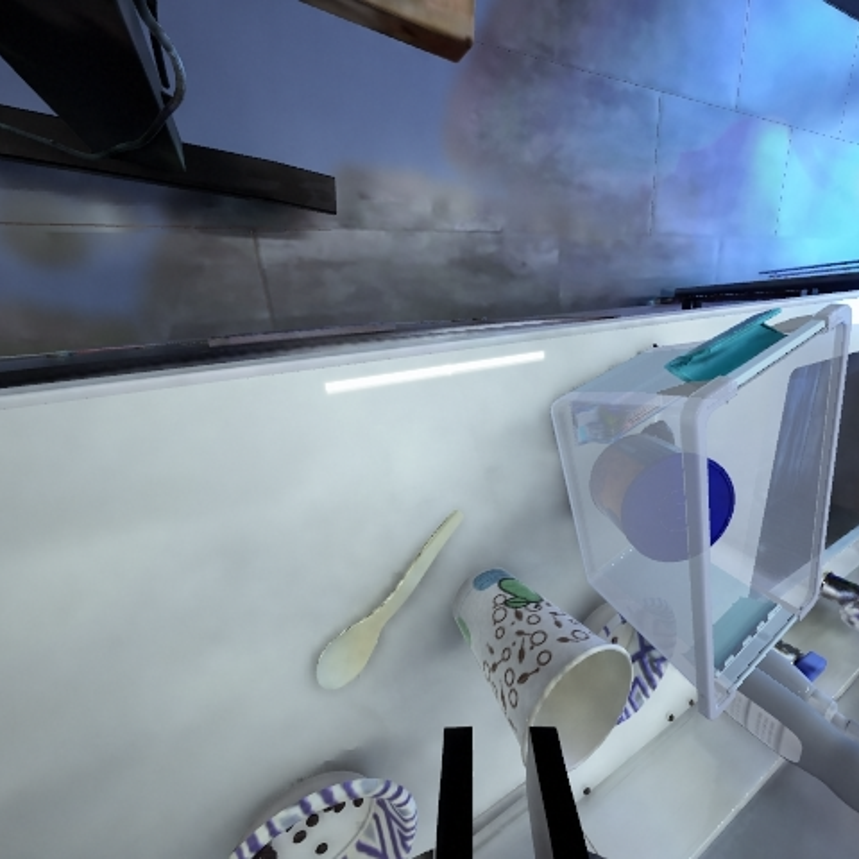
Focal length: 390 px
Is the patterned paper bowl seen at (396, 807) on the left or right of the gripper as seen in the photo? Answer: Left, judging by the image.
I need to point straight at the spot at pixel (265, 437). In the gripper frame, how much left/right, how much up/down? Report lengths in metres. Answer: To center the spot at pixel (265, 437) on the tool axis, the gripper moves 0.121 metres left and 0.053 metres up.
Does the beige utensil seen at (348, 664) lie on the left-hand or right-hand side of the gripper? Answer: Left, no doubt.
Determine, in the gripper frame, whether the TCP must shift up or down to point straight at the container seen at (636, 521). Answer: You'd move down.
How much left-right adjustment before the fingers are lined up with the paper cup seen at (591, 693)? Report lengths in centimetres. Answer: Close to 7.9 centimetres right.
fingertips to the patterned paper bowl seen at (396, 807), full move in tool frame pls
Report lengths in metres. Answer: You'd move 0.061 metres left, 0.238 metres down and 0.141 metres forward.
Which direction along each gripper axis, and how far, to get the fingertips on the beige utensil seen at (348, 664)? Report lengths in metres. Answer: The TCP reaches the beige utensil seen at (348, 664) after a tool-frame translation of 0.092 metres left, 0.117 metres down and 0.150 metres forward.
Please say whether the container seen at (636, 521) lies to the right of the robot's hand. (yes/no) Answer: yes
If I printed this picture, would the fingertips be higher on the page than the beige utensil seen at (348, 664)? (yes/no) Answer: No.
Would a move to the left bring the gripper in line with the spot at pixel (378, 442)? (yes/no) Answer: yes
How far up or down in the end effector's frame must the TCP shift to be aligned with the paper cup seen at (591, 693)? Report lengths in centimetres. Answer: The gripper should go 13.3 centimetres down.
